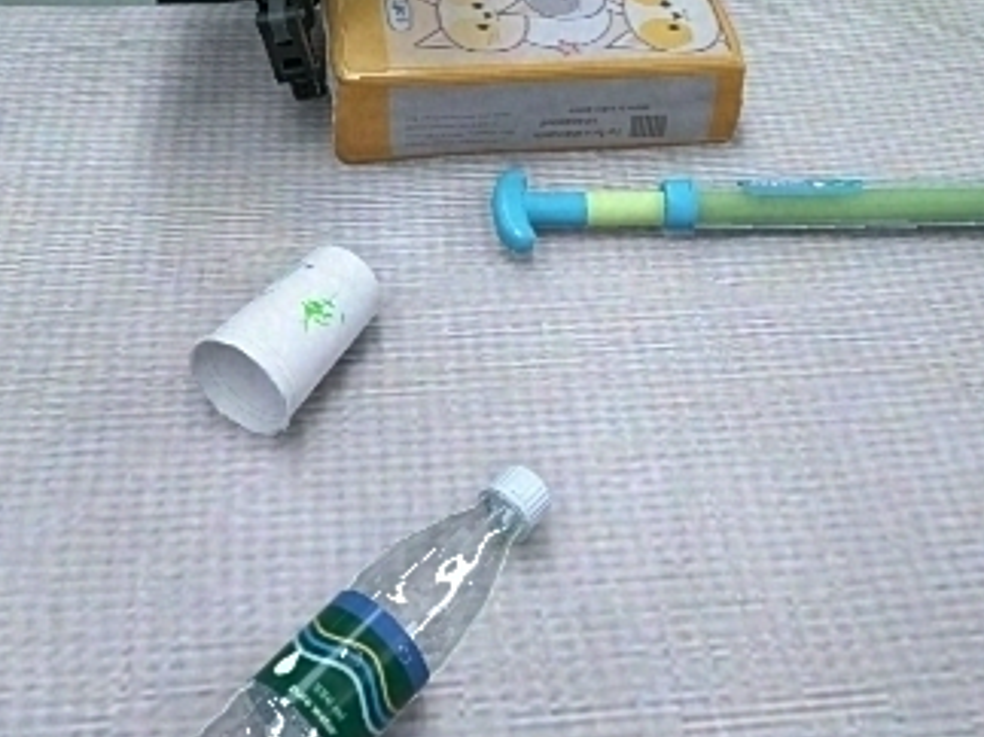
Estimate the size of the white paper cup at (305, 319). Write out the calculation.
Actual span ≈ 11.5 cm
Edges: (216, 409), (363, 262)
Span in pixels = √((363 - 216)² + (409 - 262)²) = 208 px
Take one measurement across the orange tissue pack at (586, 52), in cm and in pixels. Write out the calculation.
Actual span ≈ 27.2 cm
Edges: (326, 58), (740, 50)
Span in pixels = √((740 - 326)² + (58 - 50)²) = 414 px
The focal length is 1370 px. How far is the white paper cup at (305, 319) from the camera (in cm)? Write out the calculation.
Depth = focal length × actual span / span in pixels = 1370 × 11.5 / 208 = 75.7 cm
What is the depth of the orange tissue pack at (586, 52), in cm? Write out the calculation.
Depth = focal length × actual span / span in pixels = 1370 × 27.2 / 414 = 90.0 cm
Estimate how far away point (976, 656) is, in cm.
68.9
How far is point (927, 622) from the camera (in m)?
0.700
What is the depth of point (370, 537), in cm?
71.7
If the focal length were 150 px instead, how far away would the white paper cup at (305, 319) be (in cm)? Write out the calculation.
Depth = focal length × actual span / span in pixels = 150 × 11.5 / 208 = 8.3 cm
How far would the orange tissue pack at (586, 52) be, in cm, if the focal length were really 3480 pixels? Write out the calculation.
Depth = focal length × actual span / span in pixels = 3480 × 27.2 / 414 = 228.6 cm
